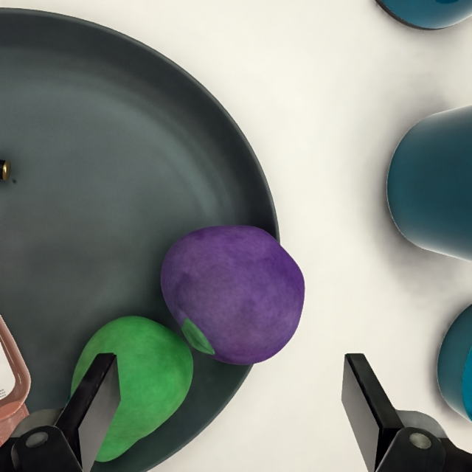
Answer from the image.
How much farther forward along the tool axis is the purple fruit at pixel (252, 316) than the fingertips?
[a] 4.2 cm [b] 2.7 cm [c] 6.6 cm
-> [b]
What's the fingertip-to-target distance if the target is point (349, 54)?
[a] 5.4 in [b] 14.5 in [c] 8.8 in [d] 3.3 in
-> [c]
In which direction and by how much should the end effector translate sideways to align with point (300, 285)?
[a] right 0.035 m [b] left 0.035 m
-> [a]
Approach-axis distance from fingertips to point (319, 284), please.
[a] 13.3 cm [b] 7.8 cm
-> [a]
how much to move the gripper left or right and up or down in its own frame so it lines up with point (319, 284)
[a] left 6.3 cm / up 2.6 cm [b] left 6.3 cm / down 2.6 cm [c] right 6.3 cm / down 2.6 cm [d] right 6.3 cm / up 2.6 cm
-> [c]
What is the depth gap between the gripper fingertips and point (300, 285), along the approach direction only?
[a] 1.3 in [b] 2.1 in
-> [b]
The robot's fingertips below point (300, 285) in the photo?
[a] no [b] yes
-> [b]
